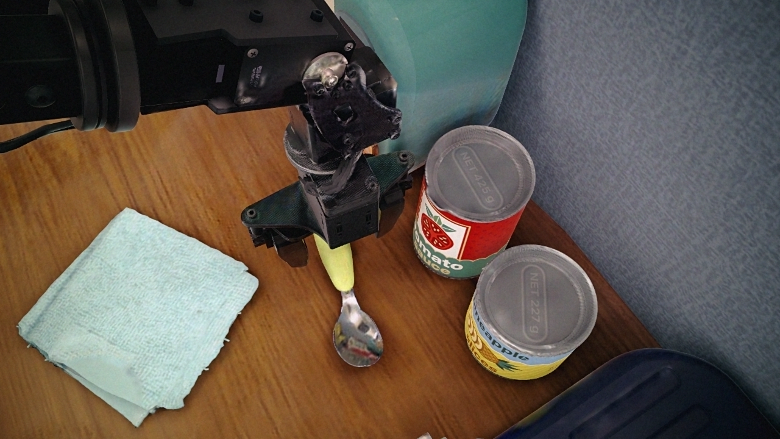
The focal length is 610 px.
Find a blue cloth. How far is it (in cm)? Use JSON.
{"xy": [168, 318], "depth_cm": 38.7}
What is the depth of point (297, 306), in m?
0.400
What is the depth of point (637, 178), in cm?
34.9
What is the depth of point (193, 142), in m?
0.461
